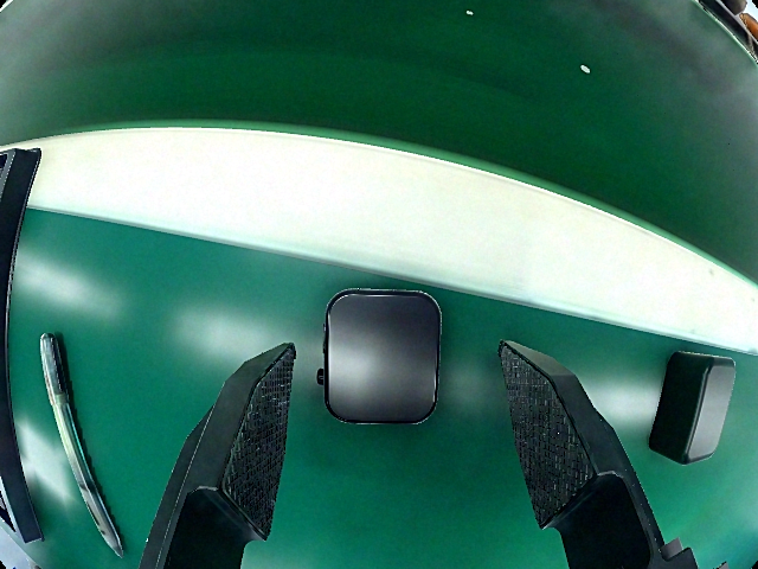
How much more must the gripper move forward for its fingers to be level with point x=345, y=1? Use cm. ~12cm
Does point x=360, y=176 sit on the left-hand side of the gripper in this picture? yes
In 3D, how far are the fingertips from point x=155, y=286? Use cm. ~10cm
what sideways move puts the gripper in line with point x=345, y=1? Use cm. left by 2cm
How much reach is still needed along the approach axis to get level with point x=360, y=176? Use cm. ~5cm
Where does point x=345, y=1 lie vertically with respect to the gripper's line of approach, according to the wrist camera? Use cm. up by 13cm
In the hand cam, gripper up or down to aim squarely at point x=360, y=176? up
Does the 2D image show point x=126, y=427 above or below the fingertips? below
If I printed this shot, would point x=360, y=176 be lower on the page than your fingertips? no
